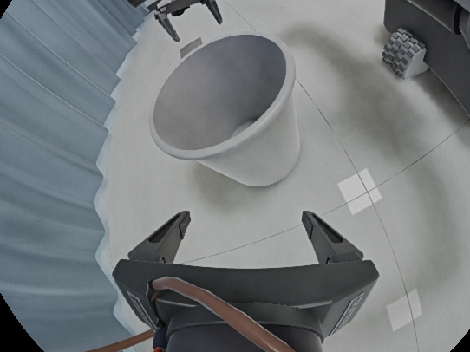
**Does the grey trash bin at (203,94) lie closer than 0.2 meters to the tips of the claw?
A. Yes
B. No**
B. No

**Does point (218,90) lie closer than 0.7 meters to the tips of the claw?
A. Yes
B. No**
A. Yes

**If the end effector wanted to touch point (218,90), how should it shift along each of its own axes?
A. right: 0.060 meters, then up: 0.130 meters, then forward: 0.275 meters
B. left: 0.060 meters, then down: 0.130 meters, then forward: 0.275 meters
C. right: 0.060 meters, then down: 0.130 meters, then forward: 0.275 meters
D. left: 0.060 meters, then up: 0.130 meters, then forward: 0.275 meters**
D. left: 0.060 meters, then up: 0.130 meters, then forward: 0.275 meters

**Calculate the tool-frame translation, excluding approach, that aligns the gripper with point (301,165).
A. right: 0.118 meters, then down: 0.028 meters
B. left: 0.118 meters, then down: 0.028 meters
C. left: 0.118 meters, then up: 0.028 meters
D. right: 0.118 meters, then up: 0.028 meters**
A. right: 0.118 meters, then down: 0.028 meters

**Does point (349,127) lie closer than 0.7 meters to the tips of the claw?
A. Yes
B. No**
A. Yes

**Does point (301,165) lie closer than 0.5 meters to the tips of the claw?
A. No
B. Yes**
B. Yes

